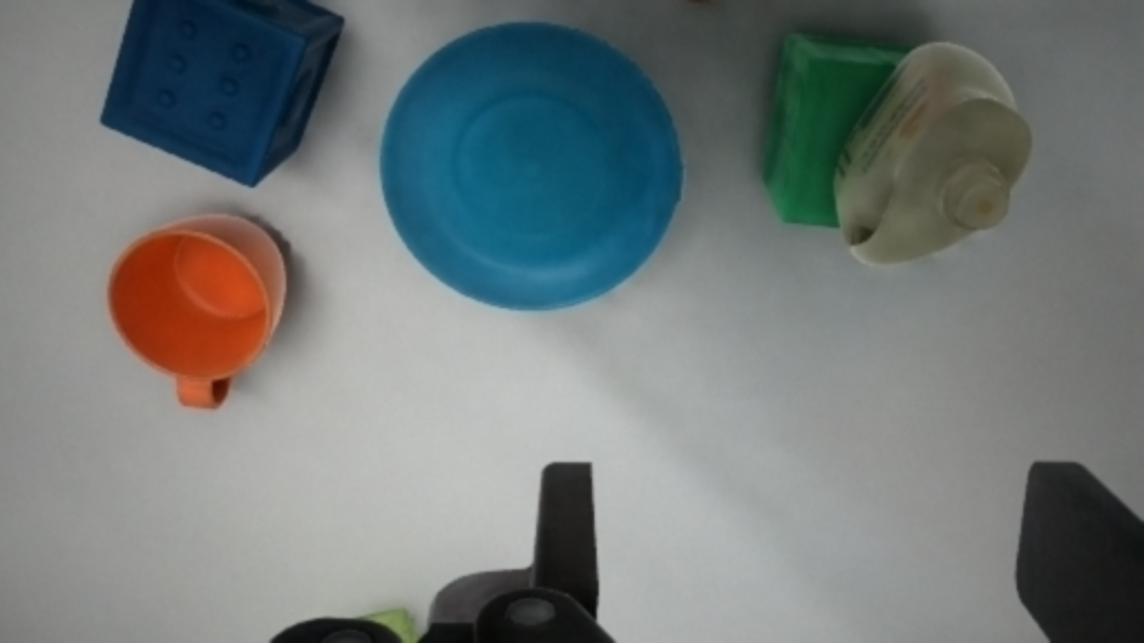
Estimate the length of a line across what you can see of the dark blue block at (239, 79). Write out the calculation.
Actual size ~ 7.3 cm
Edge pixels: (123, 36), (313, 107)
Size in the image = sqrt((313 - 123)**2 + (107 - 36)**2) = 203 px
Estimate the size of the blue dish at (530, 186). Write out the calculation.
Actual size ~ 9.8 cm
Edge pixels: (379, 166), (681, 166)
Size in the image = 681 - 379 = 302 px
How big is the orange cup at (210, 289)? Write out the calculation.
Actual size ~ 6.4 cm
Edge pixels: (142, 359), (266, 234)
Size in the image = sqrt((266 - 142)**2 + (359 - 234)**2) = 176 px
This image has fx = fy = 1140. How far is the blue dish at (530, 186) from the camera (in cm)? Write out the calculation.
Distance from the camera = focal length * actual size / size in the image = 1140 * 9.8 / 302 = 37.0 cm
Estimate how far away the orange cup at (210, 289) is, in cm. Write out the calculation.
Distance from the camera = focal length * actual size / size in the image = 1140 * 6.4 / 176 = 41.5 cm
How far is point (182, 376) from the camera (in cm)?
41.5
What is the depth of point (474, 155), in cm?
37.6
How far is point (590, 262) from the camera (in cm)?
39.0
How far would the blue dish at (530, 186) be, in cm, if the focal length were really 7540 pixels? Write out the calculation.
Distance from the camera = focal length * actual size / size in the image = 7540 * 9.8 / 302 = 244.7 cm
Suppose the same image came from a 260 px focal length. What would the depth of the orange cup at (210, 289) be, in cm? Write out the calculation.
Distance from the camera = focal length * actual size / size in the image = 260 * 6.4 / 176 = 9.5 cm
